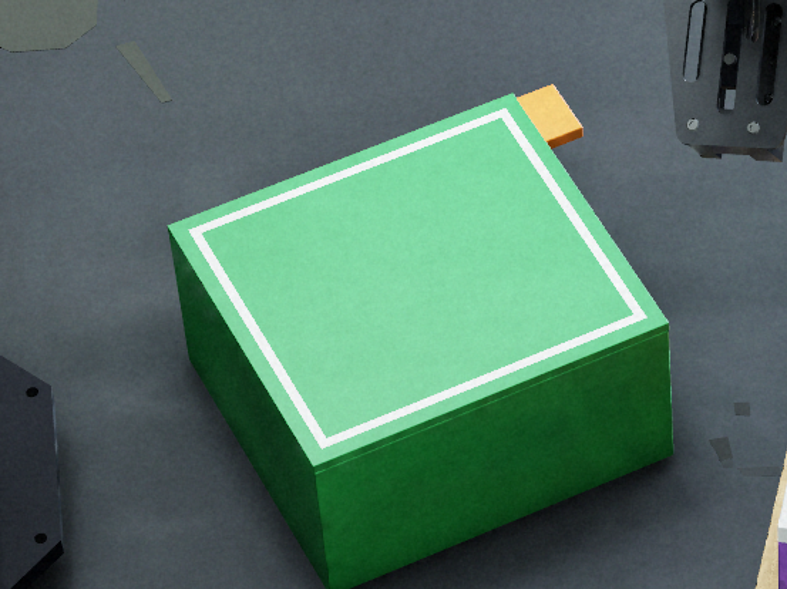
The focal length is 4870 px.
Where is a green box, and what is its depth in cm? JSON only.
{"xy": [392, 411], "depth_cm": 201.4}
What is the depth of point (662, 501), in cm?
210.1
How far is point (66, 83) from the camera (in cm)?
224.8
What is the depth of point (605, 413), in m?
2.069
